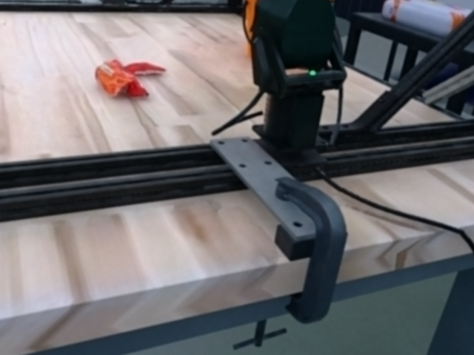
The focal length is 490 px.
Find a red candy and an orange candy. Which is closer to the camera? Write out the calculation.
Red candy: at (138, 71), depth ≈ 81.2 cm
Orange candy: at (112, 78), depth ≈ 71.9 cm
Comparison: 71.9 < 81.2
Closer: orange candy
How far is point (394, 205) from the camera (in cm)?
50.6
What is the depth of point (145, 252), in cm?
40.1
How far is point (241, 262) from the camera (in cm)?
40.0
